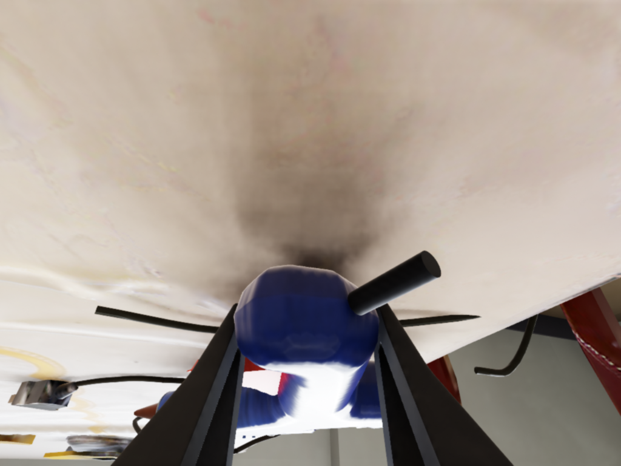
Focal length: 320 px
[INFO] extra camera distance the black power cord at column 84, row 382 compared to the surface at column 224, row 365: 5.7 in
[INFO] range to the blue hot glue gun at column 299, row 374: 3.8 in
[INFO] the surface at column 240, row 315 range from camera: 3.8 in
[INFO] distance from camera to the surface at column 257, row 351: 3.5 in
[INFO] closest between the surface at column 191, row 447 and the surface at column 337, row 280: the surface at column 191, row 447
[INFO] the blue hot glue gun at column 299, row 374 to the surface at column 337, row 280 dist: 1.2 in
